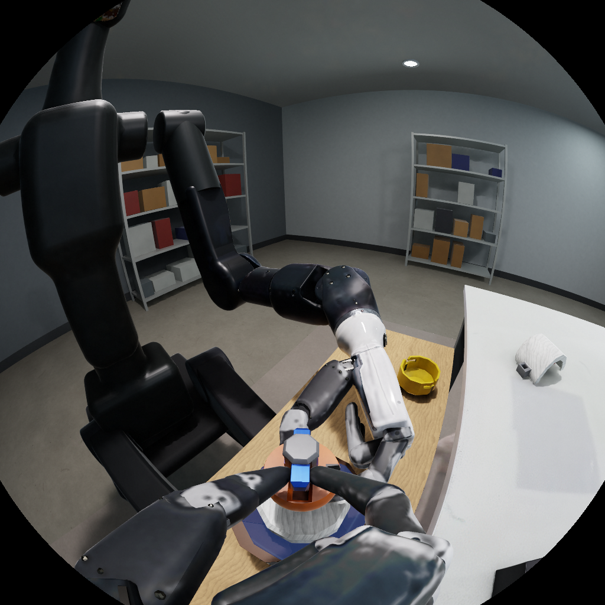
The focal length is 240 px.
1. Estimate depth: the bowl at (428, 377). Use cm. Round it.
Depth: 38 centimetres.
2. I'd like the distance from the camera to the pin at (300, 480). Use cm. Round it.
Close to 9 centimetres.
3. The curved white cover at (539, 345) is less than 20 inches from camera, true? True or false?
True.
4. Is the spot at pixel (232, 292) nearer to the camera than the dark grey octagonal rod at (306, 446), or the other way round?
The dark grey octagonal rod at (306, 446).
